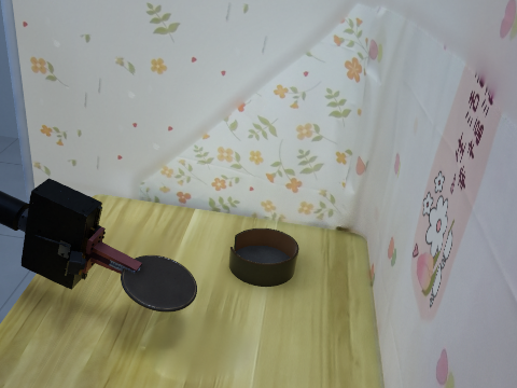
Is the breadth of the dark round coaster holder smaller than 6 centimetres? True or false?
false
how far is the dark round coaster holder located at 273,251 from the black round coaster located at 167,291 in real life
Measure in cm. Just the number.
30.2
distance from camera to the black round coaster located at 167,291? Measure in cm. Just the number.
75.1
